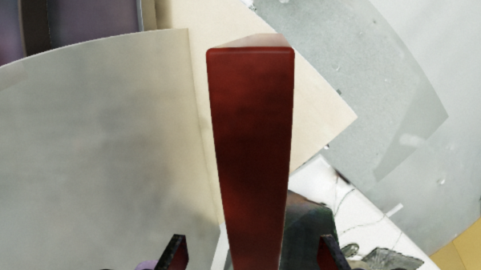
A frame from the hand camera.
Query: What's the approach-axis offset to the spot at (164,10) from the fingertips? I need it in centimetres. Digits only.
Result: 20.0
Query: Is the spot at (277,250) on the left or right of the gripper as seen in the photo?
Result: right
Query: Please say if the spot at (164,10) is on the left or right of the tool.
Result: left
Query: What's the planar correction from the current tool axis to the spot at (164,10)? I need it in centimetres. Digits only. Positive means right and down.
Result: -13.8, -24.0
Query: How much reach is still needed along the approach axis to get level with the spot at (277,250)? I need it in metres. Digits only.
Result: 0.007
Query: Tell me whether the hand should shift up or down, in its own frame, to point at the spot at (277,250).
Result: down
